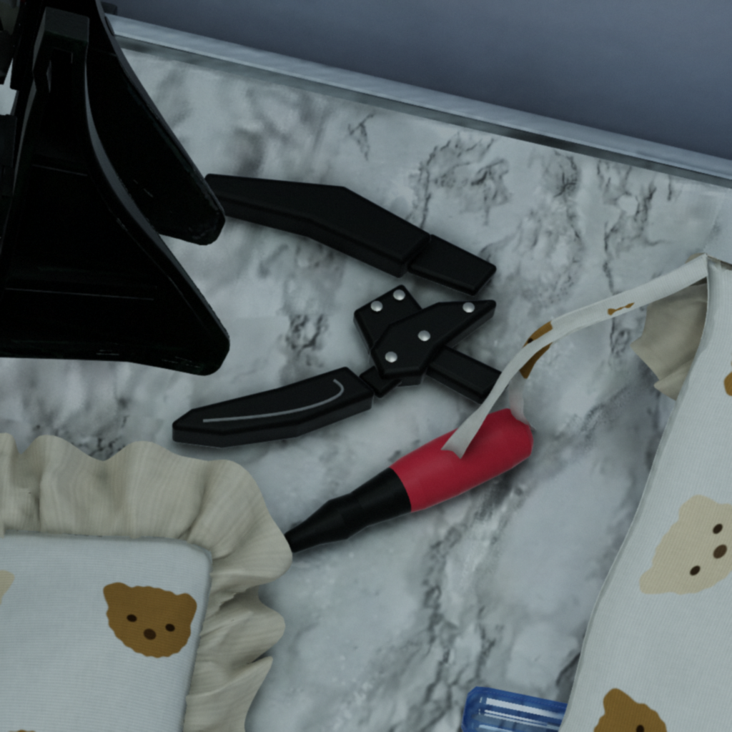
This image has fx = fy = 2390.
true distance the spot at x=61, y=658 to the spot at x=520, y=305 - 0.281 metres
the spot at x=362, y=385 / the spot at x=719, y=695 distance - 0.231 metres
closest between the spot at x=362, y=385 and the spot at x=124, y=141 - The spot at x=124, y=141
the spot at x=444, y=352 farther than the spot at x=719, y=695 by - 0.171 metres
the spot at x=617, y=604 depth from viewpoint - 0.897 metres
